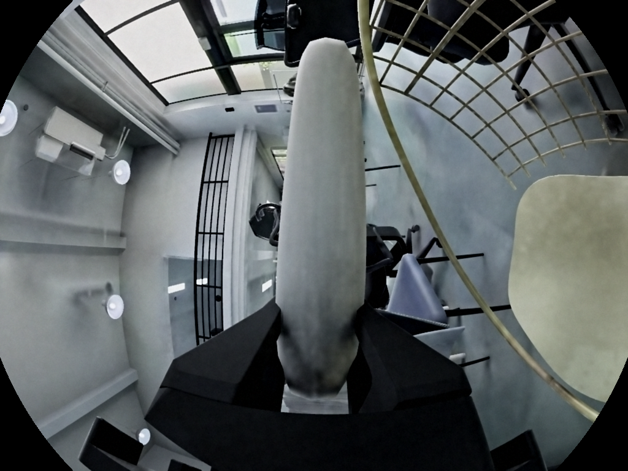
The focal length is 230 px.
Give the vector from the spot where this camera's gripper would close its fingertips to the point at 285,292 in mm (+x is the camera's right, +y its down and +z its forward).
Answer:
(-12, -10, -39)

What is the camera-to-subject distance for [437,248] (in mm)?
1326

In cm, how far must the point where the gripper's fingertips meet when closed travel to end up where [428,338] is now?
51.5

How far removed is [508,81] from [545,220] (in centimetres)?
84.8

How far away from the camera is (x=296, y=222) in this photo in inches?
3.14

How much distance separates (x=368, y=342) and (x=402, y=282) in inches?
31.78

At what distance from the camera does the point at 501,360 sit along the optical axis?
0.63m

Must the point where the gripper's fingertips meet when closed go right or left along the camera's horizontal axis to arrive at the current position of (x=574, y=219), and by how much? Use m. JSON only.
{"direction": "right", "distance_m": 0.326}

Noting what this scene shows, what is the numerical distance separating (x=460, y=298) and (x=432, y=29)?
1.18 metres

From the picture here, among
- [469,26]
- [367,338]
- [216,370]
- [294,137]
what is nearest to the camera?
[216,370]

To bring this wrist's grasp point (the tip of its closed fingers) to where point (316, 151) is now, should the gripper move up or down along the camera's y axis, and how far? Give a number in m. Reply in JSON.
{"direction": "up", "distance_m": 0.061}

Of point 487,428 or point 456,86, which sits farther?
point 456,86

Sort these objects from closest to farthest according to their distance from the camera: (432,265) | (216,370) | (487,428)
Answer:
(216,370) → (487,428) → (432,265)

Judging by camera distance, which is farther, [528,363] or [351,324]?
[528,363]

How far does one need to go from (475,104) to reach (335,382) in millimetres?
1298

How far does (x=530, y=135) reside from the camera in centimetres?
19.6

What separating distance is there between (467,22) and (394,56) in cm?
30.5

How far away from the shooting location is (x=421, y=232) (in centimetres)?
158.3

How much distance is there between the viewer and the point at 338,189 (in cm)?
8.1

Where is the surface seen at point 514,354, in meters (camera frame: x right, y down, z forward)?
(0.767, 0.457, 0.568)

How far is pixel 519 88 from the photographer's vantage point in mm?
156

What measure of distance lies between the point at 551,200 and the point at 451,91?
48.91 inches

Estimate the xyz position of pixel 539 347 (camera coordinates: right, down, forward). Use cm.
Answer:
(32.3, 16.1, 19.1)

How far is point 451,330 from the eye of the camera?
490 mm

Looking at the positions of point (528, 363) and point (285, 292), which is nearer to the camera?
point (285, 292)

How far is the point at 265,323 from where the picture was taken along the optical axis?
0.221ft

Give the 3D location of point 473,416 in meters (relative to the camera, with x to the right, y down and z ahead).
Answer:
(0.032, 0.036, 0.028)
